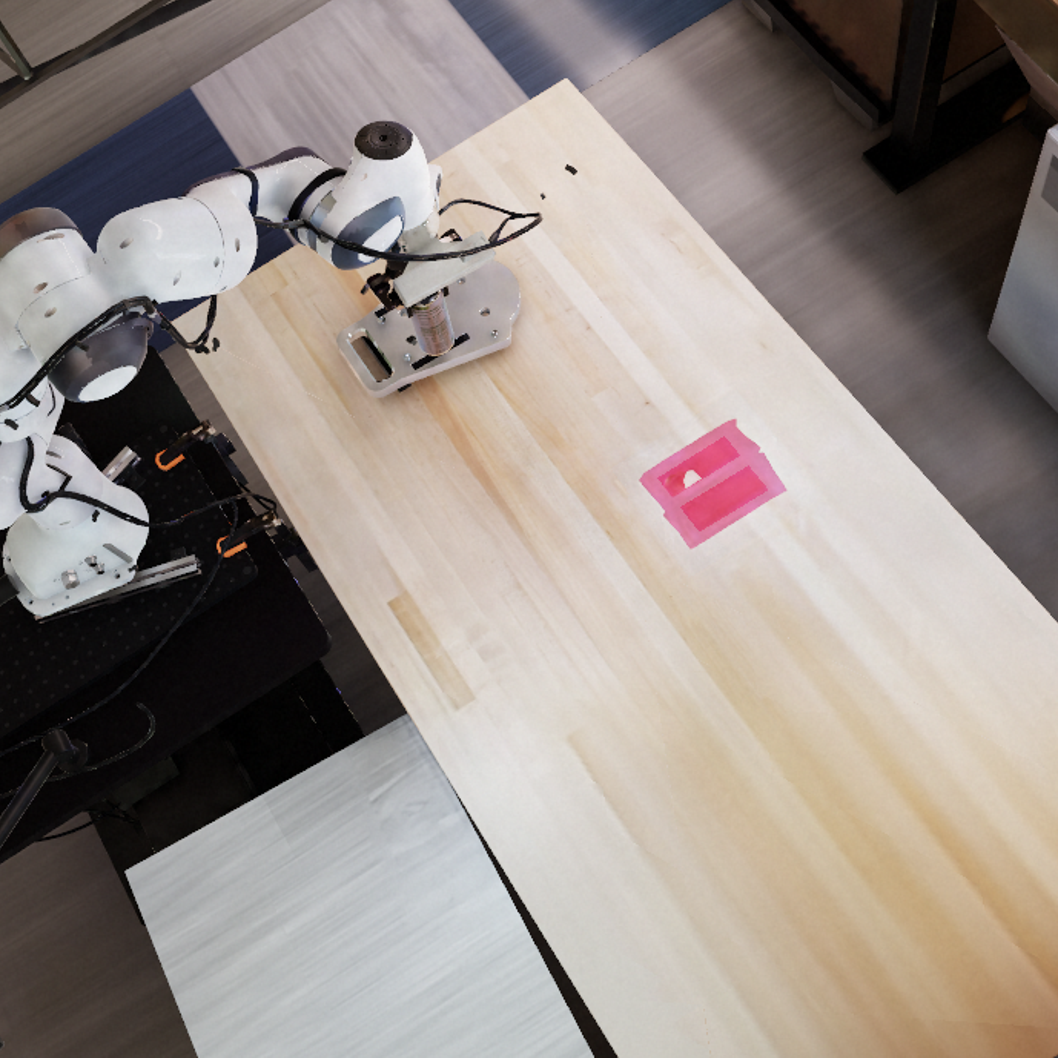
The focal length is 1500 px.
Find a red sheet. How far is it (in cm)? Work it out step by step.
Position in the image: (748, 501)
Endpoints: (648, 525), (780, 440)
Size in the image = sqrt((780 - 648)**2 + (525 - 440)**2) = 157 px
Real size ~ 21.6 cm
Depth = focal length * real size / size in the image = 1500 * 21.6 / 157 = 206.4 cm
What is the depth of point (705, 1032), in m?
1.787
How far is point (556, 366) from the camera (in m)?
2.199
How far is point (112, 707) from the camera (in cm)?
212.5
